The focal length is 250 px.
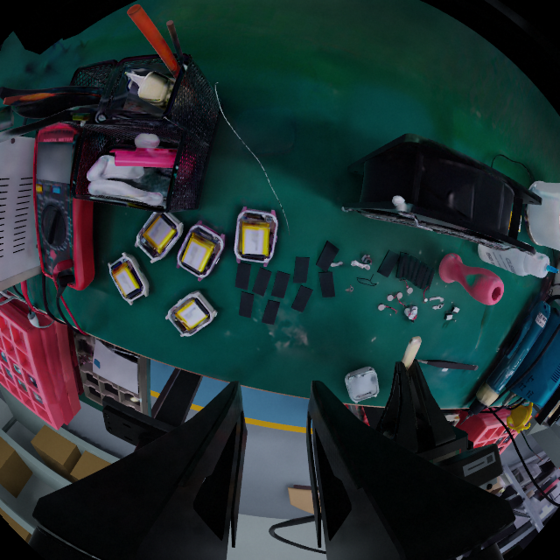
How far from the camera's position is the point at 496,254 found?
193 mm

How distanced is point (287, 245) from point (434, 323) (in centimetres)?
19.4

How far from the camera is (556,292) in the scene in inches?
8.81

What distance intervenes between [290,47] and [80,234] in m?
0.273

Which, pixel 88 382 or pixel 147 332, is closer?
pixel 147 332

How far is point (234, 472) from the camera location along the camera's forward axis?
0.069 metres

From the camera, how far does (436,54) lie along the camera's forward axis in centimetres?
16.0

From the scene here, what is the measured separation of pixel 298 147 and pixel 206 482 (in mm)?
237

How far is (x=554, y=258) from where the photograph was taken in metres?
0.223

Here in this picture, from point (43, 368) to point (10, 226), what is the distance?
43.9 centimetres

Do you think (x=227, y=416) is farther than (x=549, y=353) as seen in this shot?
No

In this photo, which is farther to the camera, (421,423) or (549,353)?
(549,353)

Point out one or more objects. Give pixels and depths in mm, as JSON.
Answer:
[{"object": "blue electric screwdriver", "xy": [528, 339], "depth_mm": 234}, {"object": "pink tray", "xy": [29, 352], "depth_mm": 336}, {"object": "black fan", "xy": [402, 178], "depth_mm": 121}, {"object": "black mesh organiser", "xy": [150, 122], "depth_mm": 125}]

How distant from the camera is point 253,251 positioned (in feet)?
0.718

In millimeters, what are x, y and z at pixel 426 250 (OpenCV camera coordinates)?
(152, -30, 229)

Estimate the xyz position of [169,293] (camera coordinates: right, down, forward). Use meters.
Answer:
(-0.116, 0.014, 0.245)

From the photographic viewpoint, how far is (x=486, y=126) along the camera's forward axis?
0.598 feet

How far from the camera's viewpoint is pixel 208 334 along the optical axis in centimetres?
25.9
